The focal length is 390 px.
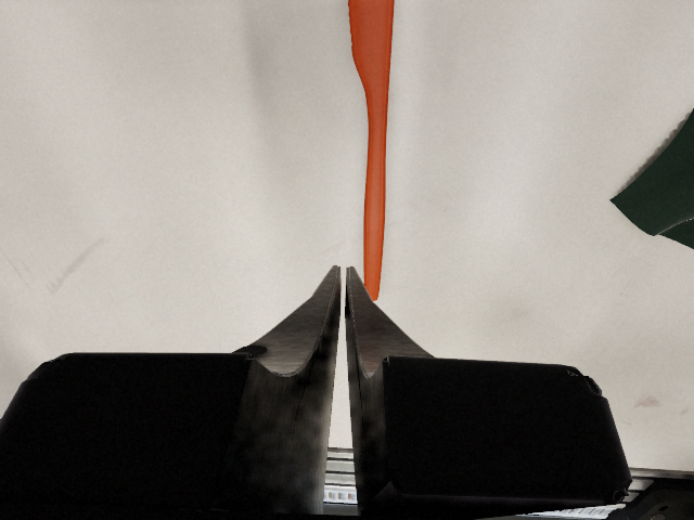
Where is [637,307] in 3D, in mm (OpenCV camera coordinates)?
(181, 29, 245)

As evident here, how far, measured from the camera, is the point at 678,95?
169mm

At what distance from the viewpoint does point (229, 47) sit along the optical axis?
16.6 cm

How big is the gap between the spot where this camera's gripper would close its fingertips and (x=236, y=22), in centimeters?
10.9

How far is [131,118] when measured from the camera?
0.616ft

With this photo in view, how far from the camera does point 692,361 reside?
0.898 ft

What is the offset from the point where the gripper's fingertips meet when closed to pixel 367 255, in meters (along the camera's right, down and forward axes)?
(0.013, -0.003, 0.083)

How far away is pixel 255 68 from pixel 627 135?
0.562 ft

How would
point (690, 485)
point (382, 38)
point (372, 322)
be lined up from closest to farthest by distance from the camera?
point (372, 322) → point (382, 38) → point (690, 485)

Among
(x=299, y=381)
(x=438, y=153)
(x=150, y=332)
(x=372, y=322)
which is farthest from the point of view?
(x=150, y=332)

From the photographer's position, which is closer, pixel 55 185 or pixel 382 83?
pixel 382 83

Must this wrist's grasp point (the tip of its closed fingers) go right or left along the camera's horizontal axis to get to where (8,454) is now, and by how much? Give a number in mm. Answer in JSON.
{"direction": "left", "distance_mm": 24}

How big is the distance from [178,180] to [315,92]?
0.087 metres

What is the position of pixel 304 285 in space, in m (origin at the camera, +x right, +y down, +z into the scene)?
(-0.027, 0.016, 0.249)

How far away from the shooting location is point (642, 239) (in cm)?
21.5

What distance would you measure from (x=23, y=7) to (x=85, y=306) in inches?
7.14

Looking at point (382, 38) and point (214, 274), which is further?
point (214, 274)

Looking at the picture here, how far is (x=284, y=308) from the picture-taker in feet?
0.861

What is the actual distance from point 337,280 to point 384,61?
0.325 ft

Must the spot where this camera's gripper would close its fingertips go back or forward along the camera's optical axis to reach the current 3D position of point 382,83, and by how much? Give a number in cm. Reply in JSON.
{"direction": "forward", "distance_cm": 2.7}

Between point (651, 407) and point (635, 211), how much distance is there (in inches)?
7.97

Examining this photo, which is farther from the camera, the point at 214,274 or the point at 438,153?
the point at 214,274

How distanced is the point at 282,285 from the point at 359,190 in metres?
0.084

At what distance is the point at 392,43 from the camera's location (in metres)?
0.162

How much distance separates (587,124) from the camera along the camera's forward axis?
17.8cm

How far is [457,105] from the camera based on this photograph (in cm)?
17.6

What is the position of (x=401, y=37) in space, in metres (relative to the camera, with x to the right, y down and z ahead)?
(0.022, -0.091, 0.161)
